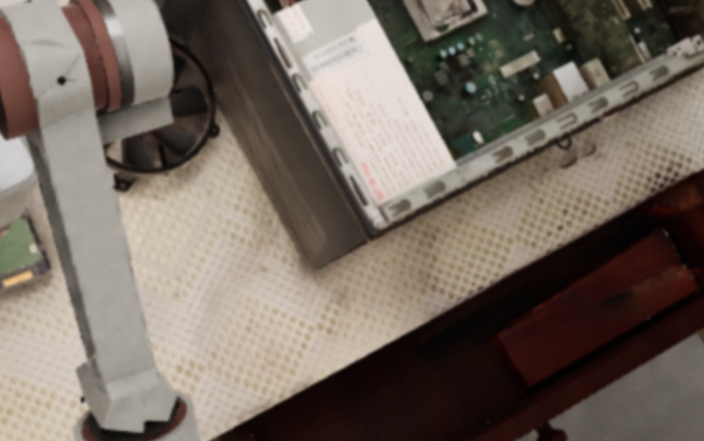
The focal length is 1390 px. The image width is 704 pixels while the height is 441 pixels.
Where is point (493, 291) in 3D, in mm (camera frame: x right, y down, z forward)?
(107, 54, 1054)

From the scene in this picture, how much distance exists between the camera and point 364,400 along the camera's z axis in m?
1.004

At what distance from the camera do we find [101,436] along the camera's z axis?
586 mm

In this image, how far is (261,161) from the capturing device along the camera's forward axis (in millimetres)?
928

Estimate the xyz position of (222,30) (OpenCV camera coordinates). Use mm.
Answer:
(-82, -119, 882)

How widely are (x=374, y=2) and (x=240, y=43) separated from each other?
0.491 feet

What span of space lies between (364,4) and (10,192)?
0.288 metres

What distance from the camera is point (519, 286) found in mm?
1061

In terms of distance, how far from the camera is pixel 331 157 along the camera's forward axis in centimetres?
81.9

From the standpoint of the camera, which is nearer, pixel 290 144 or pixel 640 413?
pixel 290 144

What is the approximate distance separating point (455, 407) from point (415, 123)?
267mm

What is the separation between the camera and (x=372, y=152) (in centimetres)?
83.5

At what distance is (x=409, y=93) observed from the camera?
0.851m

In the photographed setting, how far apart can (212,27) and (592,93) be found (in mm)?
246

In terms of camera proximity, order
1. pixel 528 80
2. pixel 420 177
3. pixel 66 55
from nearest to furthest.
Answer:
1. pixel 66 55
2. pixel 420 177
3. pixel 528 80

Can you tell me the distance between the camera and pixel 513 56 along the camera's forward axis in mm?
1004

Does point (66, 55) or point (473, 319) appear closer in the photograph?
point (66, 55)
